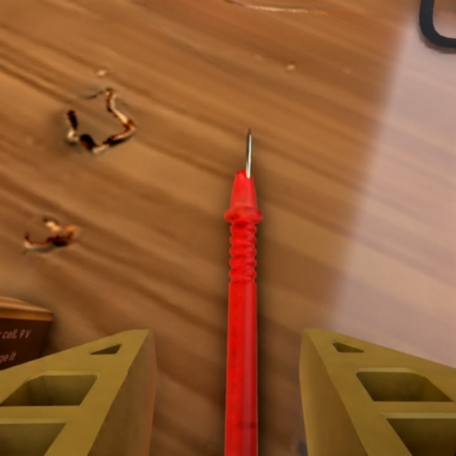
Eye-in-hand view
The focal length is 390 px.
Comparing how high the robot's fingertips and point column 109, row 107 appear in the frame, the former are lower.
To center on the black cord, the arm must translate right.
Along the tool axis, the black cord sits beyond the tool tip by 86 mm.
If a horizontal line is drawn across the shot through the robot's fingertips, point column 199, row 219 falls above it.
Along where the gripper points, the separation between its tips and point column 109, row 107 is 74 mm.
